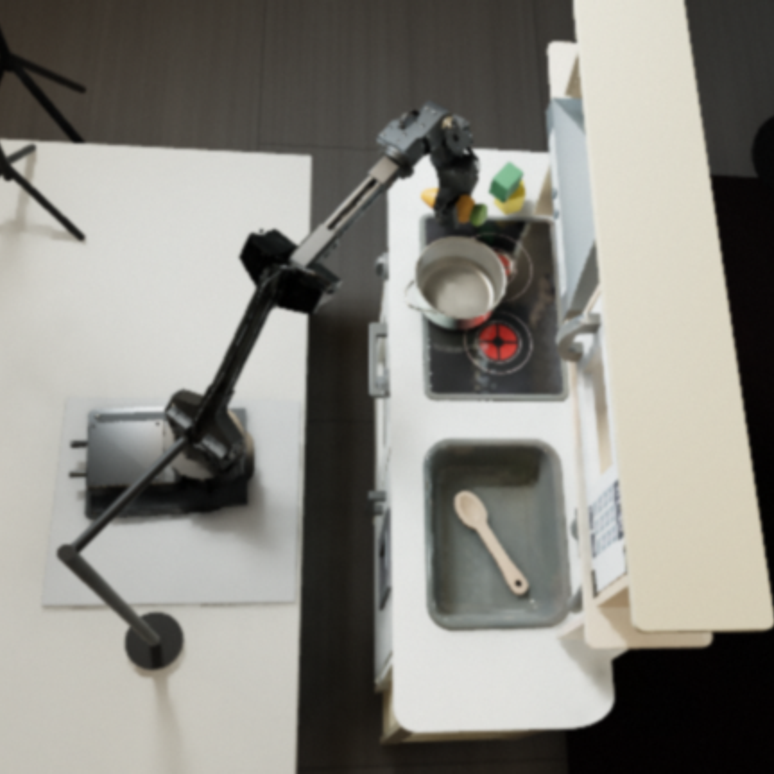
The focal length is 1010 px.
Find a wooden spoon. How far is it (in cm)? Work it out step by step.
Position in the image: (463, 502)
Edge pixels: (458, 494), (526, 588)
Span in pixels = √((526 - 458)² + (588 - 494)²) = 116 px
Actual span ≈ 14.8 cm
Distance from the camera = focal length · actual span / span in pixels = 1010 · 14.8 / 116 = 128.9 cm
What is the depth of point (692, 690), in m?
1.776
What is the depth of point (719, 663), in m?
1.801
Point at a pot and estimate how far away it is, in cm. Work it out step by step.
Position in the image: (470, 266)
Edge pixels: (415, 261), (498, 302)
Span in pixels = √((498 - 415)² + (302 - 261)²) = 93 px
Actual span ≈ 12.8 cm
Distance from the camera = focal length · actual span / span in pixels = 1010 · 12.8 / 93 = 139.0 cm
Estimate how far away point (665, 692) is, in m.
1.767
